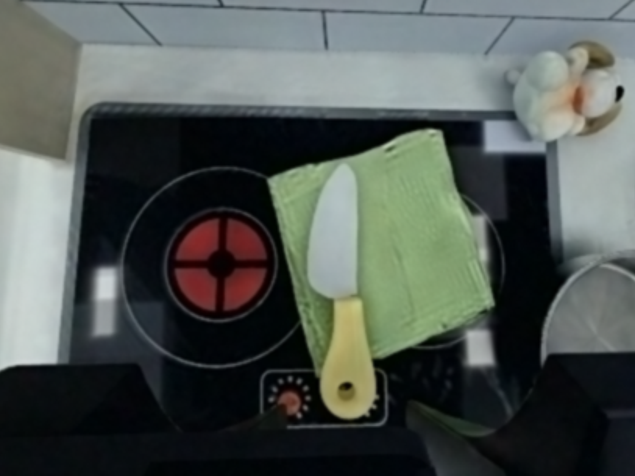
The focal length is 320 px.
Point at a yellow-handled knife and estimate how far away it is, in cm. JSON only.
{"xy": [331, 211], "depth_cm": 17.0}
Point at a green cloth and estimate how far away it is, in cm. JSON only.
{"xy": [418, 253], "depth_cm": 17.4}
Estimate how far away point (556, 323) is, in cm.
18.0
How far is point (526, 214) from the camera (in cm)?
18.6
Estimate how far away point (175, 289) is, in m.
0.174
